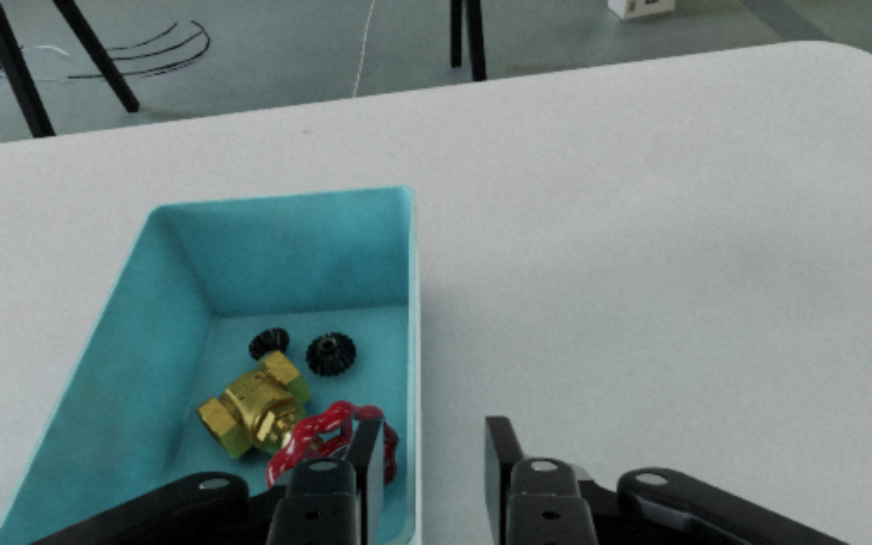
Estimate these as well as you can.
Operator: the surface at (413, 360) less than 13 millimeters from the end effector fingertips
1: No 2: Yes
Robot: 1
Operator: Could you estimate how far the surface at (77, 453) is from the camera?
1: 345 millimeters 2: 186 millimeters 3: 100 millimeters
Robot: 2
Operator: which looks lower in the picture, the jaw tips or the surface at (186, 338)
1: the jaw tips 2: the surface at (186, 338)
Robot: 1
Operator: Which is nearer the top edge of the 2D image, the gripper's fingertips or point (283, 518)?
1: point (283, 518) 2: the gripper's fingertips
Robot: 2
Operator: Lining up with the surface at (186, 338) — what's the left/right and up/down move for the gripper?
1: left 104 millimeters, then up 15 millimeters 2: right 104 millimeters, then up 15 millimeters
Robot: 1
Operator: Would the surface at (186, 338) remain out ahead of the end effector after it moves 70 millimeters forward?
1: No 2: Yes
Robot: 2
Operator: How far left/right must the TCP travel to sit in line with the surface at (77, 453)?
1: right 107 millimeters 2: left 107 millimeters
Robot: 2
